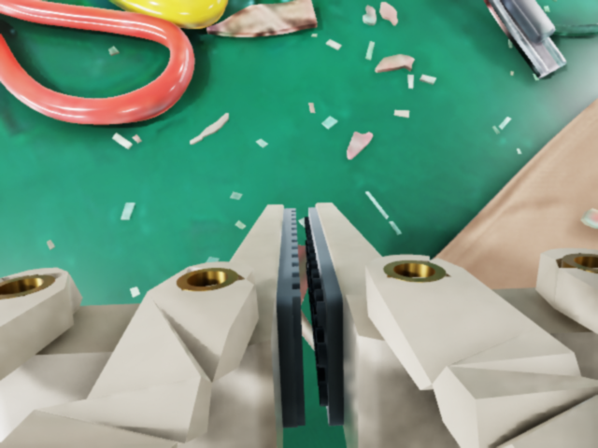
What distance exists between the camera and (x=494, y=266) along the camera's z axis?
0.149 metres

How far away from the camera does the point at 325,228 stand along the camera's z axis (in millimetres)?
77

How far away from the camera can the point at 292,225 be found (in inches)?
3.27

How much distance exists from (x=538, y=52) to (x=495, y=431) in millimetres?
199

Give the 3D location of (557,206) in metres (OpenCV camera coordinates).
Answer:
(0.100, -0.007, 0.155)

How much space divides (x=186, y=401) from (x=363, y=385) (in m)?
0.020

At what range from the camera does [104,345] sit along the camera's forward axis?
1.44 inches

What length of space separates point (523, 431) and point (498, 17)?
0.658 ft

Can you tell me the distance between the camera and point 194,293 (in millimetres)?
36

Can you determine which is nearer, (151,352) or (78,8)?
(151,352)

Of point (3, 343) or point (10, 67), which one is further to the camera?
point (10, 67)

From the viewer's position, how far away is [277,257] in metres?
0.061

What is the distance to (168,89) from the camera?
0.532 ft

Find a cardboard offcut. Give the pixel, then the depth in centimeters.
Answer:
[301, 12], 18.0 centimeters

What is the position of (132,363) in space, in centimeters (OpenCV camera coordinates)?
(-1.2, 1.0, 2.8)

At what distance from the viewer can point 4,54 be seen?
168mm

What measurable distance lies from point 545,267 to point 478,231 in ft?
0.388

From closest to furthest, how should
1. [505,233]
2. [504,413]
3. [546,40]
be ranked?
[504,413] → [505,233] → [546,40]
